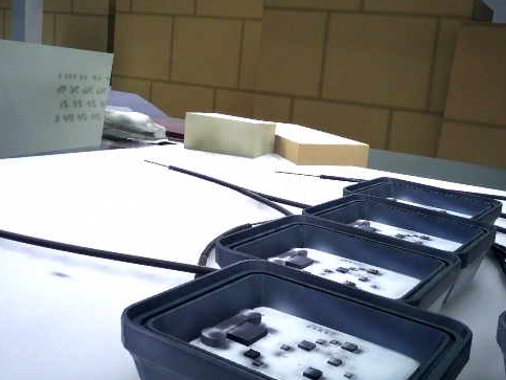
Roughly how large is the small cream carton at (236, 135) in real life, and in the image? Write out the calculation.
Actual span ≈ 15.0 cm
Endpoints: (185, 129), (274, 141)
Span in pixels = √((274 − 185)² + (141 − 129)²) = 90 px
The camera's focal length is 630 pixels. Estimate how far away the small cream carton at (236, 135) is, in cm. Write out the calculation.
Distance = focal length × actual span / span in pixels = 630 × 15.0 / 90 = 105.0 cm
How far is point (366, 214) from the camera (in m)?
0.518
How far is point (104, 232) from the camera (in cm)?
51.0
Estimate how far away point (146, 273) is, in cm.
42.6
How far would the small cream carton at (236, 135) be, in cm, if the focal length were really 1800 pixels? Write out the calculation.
Distance = focal length × actual span / span in pixels = 1800 × 15.0 / 90 = 300.0 cm
